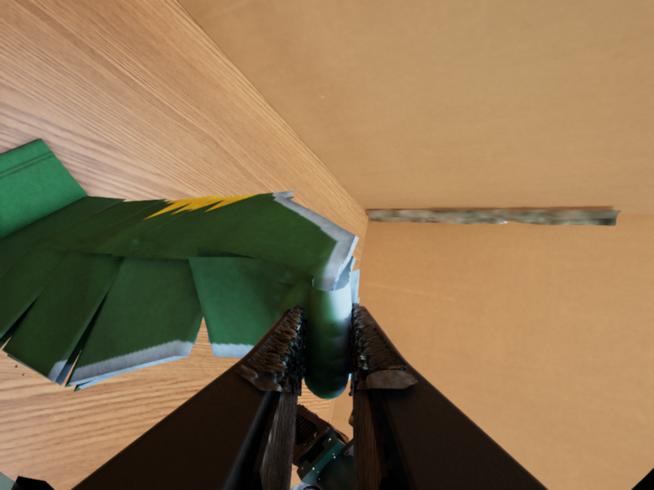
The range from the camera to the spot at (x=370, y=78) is 21 inches.
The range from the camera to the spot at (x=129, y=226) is 9 inches.
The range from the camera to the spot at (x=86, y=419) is 16 inches.
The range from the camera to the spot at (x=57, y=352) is 7 inches.
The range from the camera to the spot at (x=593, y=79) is 17 inches.
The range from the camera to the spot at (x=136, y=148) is 17 inches.
